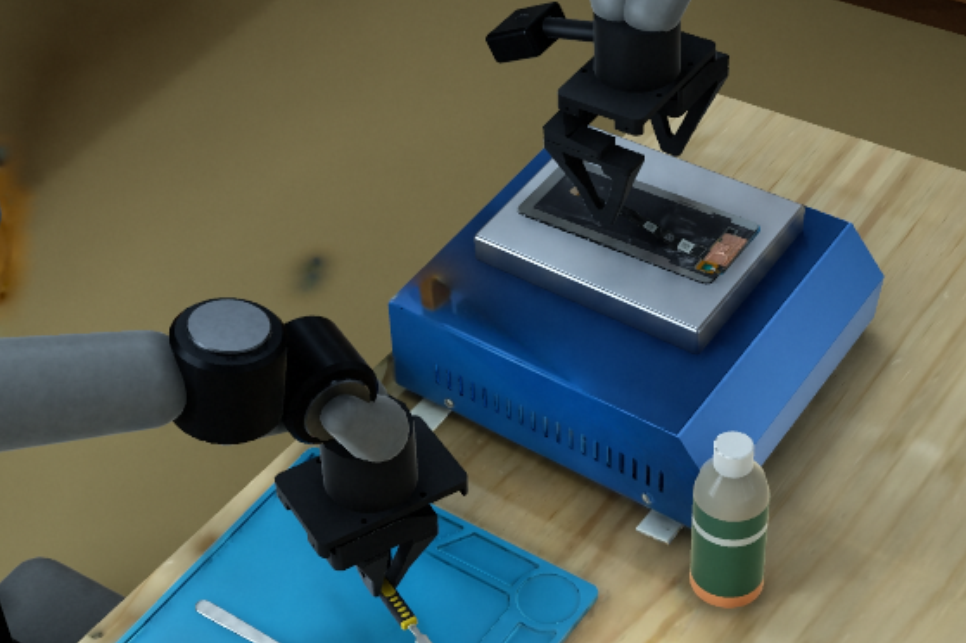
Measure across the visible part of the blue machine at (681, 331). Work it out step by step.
Actual span ≈ 27.6 cm
Endpoints: (465, 225), (813, 397)
Span in pixels = √((813 − 465)² + (397 − 225)²) = 388 px
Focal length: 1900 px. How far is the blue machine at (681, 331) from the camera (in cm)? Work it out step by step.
Depth = focal length × actual span / span in pixels = 1900 × 27.6 / 388 = 135.2 cm
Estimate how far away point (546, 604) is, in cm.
123.6
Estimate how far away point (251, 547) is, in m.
1.303
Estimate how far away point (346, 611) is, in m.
1.251
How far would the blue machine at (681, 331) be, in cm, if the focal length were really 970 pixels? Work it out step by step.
Depth = focal length × actual span / span in pixels = 970 × 27.6 / 388 = 69.0 cm
